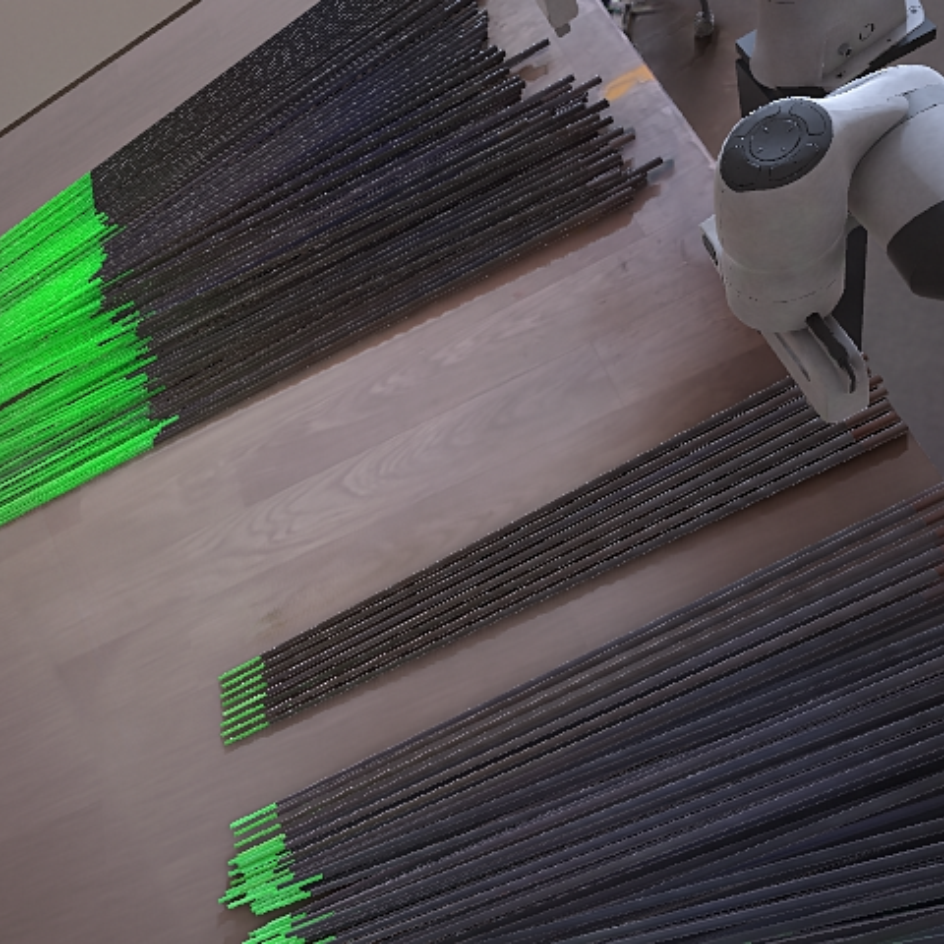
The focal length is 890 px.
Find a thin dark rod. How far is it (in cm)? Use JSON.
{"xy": [838, 457], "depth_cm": 106.6}
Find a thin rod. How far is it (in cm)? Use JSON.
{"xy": [838, 443], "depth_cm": 107.3}
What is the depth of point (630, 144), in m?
1.412
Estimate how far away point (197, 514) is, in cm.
148.7
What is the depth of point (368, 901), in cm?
105.8
